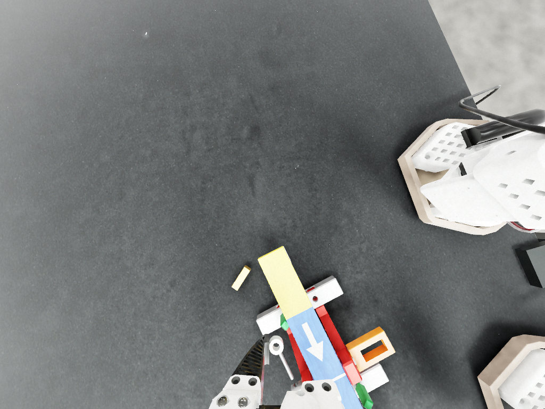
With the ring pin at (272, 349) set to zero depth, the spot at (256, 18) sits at 3 inches.
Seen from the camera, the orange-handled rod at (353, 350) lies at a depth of 6 inches.
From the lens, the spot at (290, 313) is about 6 inches away.
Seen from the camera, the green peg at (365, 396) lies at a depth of 6 inches.
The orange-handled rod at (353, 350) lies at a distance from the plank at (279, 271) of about 4 inches.
